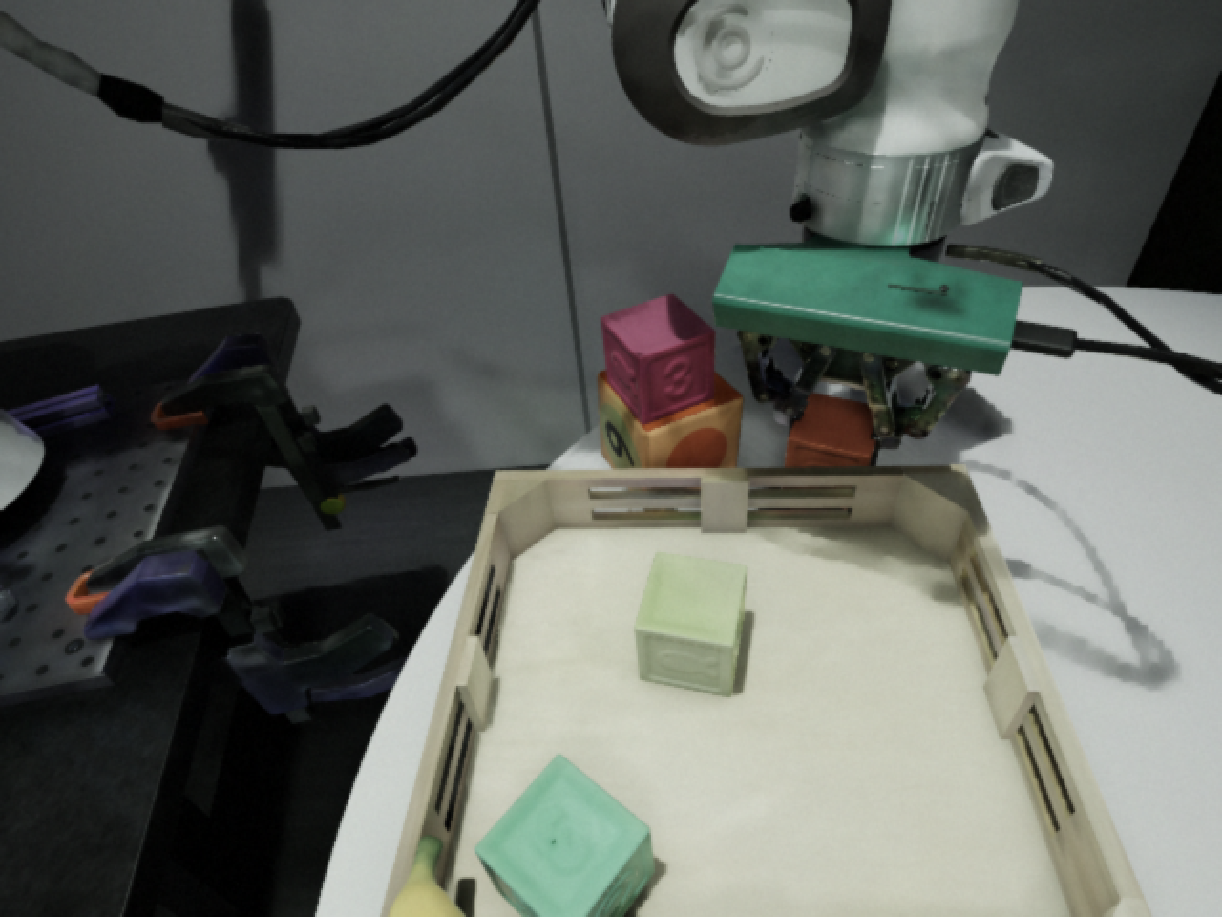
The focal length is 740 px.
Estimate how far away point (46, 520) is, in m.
0.52
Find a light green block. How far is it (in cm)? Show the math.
Location: (707, 600)
Edge pixels: (678, 687), (700, 557)
Size in the image = sqrt((700 - 678)**2 + (687 - 557)**2) = 132 px
Physical size ~ 7.3 cm
Distance from the camera = focal length * physical size / size in the image = 740 * 7.3 / 132 = 40.9 cm
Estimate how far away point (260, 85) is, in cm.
111.1
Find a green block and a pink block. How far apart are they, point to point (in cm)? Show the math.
Green block: at (560, 828), depth ~ 31.4 cm
Pink block: at (642, 339), depth ~ 44.4 cm
Offset in the image plane ~ 23.3 cm
Depth offset = 44.4 - 31.4 = 13.0 cm
Distance = sqrt(offset in the image plane**2 + depth offset**2) = sqrt(23.3**2 + 13.0**2) = 26.7 cm
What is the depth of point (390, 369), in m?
1.47
